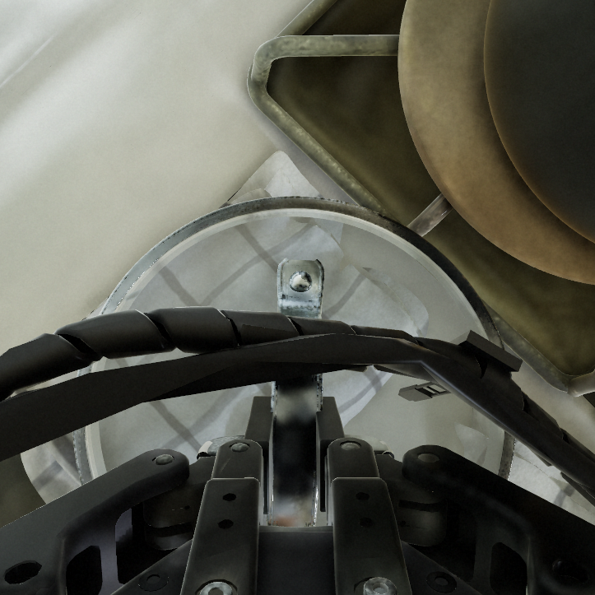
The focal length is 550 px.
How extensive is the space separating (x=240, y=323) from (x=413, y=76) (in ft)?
0.471

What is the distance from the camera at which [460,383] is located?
131 millimetres

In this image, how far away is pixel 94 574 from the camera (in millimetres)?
119

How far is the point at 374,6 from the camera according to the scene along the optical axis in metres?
0.268

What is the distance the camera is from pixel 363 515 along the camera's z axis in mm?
106

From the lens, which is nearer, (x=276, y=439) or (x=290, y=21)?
(x=276, y=439)

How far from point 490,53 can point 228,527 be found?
0.570 feet

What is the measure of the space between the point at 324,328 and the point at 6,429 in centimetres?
6.8

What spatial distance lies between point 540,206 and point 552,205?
0.067ft

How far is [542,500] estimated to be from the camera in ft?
0.388

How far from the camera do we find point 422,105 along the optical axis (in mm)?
215

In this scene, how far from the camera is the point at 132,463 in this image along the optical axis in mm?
134

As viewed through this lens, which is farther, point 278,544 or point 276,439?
point 276,439

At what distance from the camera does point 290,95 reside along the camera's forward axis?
10.19 inches

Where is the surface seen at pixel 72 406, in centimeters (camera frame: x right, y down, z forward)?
(-4.3, 2.1, 10.5)

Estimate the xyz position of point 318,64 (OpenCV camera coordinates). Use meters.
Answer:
(0.010, -0.112, 0.266)

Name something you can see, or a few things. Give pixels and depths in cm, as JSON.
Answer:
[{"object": "stove grate", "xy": [316, 44], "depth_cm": 22.4}]

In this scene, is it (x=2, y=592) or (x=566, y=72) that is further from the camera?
(x=566, y=72)
